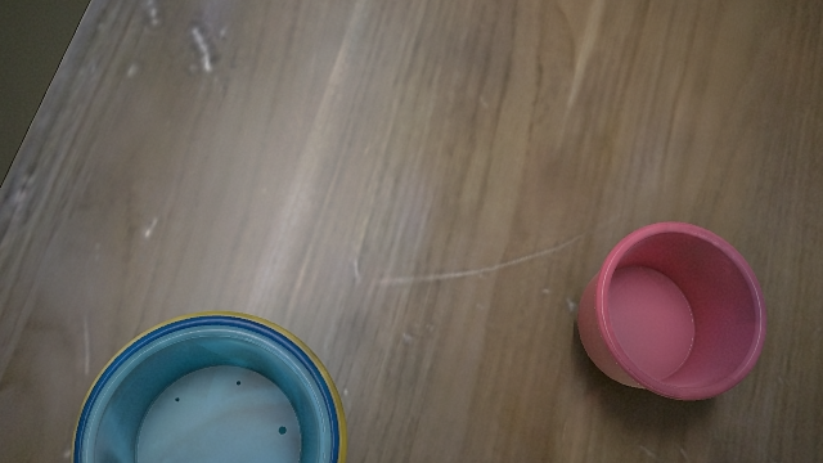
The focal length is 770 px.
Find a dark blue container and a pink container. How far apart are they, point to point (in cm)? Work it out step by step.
Dark blue container: pixel (219, 318), depth ≈ 25.9 cm
Pink container: pixel (696, 332), depth ≈ 33.3 cm
Gap across the image ≈ 18.8 cm
Depth gap = 33.3 - 25.9 = 7.4 cm
Distance = √(gap across the image² + depth gap²) = √(18.8² + 7.4²) = 20.2 cm
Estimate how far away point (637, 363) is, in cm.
32.7
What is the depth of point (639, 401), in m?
0.328
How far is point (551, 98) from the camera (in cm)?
35.9
